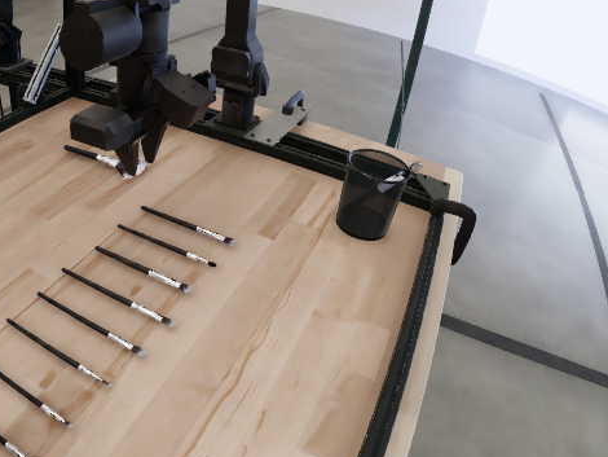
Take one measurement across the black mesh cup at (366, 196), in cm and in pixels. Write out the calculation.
Actual size ≈ 12.7 cm
Endpoints: (350, 235), (385, 151)
Size in pixels = √((385 - 350)² + (235 - 151)²) = 91 px
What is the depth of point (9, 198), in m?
0.608
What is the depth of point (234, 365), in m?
0.443
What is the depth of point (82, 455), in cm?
34.4
